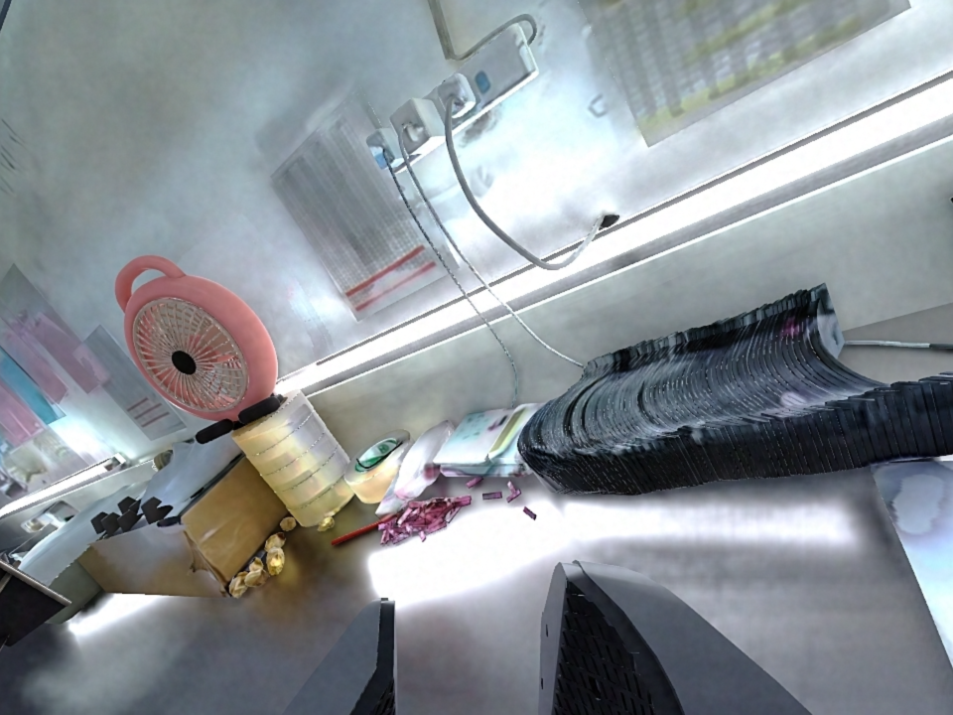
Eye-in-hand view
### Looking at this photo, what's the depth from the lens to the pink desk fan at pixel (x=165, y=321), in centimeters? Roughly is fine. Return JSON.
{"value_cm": 61}

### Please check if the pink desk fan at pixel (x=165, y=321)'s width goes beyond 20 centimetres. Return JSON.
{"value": true}

